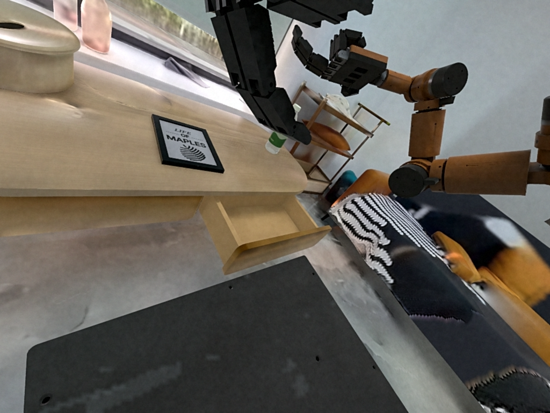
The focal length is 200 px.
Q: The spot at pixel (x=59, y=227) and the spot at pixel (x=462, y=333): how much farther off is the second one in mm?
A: 634 millimeters.
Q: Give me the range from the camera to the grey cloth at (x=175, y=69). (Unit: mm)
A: 1095 millimeters.
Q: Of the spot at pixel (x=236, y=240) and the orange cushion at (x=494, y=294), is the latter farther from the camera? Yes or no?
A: Yes.
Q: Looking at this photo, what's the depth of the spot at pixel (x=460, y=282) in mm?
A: 1180 millimeters.
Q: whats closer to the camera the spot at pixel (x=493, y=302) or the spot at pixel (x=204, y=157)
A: The spot at pixel (x=204, y=157).
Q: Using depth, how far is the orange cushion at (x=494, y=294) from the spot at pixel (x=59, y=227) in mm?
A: 1838 millimeters.
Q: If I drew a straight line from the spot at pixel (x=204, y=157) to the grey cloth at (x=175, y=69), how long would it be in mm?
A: 873 millimeters.
